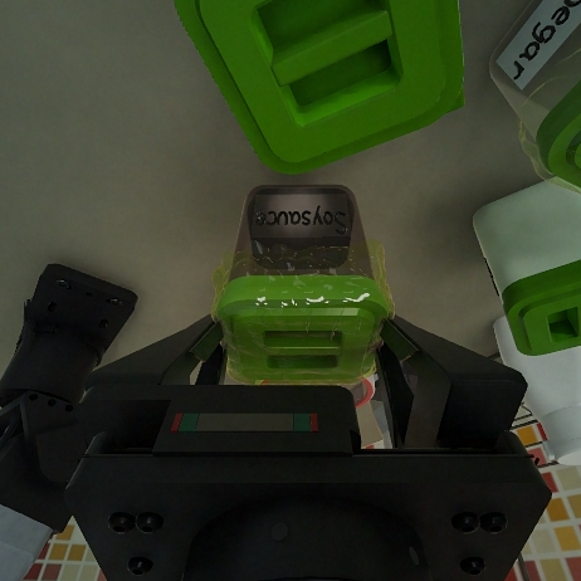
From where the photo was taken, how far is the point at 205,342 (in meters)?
0.132

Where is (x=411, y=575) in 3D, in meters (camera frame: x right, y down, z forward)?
(0.023, 0.055, 0.073)

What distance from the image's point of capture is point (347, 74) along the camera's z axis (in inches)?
4.76

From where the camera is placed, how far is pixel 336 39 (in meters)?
0.102

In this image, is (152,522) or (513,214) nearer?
(152,522)

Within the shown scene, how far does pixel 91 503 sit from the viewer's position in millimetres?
81

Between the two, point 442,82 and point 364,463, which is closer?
point 364,463

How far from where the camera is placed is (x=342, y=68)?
0.392 ft

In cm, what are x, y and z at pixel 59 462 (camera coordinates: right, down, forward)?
(-16.3, 12.1, 27.0)

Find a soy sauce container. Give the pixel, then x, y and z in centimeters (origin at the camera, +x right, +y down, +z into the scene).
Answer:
[287, 260], at (-0.1, -1.2, 15.3)

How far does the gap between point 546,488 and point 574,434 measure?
254 mm

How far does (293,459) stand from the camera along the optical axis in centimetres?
8.1

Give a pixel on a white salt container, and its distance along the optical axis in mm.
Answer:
(514, 252), 213 mm

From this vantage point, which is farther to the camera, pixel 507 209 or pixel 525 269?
pixel 507 209

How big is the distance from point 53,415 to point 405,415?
0.264 metres

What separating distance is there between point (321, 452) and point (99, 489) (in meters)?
0.046

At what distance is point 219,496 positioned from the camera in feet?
0.260

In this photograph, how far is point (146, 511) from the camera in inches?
3.24

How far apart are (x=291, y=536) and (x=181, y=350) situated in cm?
6.5
